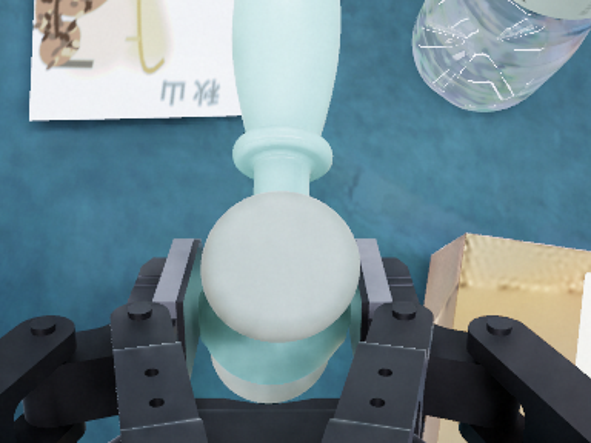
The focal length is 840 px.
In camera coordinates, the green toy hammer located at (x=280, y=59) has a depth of 0.22 metres.
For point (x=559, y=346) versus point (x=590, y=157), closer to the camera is point (x=559, y=346).
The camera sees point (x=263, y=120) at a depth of 0.22 metres.
